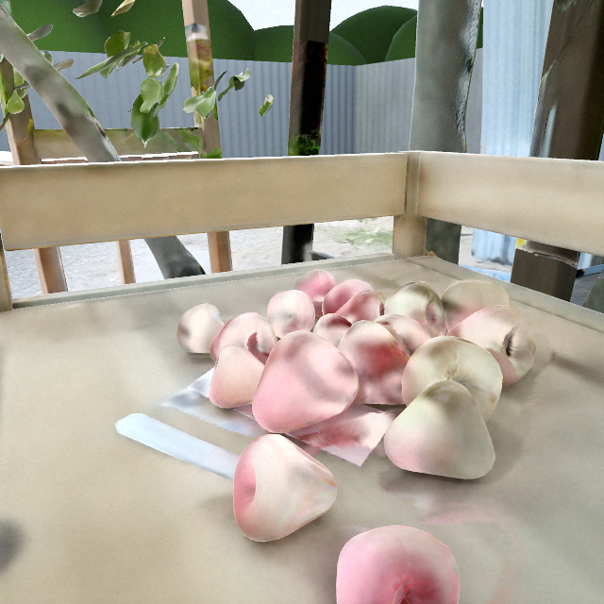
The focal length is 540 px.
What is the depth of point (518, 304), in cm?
40.2
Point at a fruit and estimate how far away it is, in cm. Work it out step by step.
Pixel: (234, 362)
Opposite edges: (225, 407), (245, 349)
Size in pixels = √((245 - 225)² + (407 - 349)²) = 61 px
Physical size ≈ 2.8 cm
Depth = focal length · physical size / size in pixels = 540 · 2.8 / 61 = 24.8 cm
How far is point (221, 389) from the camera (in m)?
0.244
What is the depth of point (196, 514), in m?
0.188
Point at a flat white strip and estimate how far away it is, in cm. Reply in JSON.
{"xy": [142, 431], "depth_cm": 23.4}
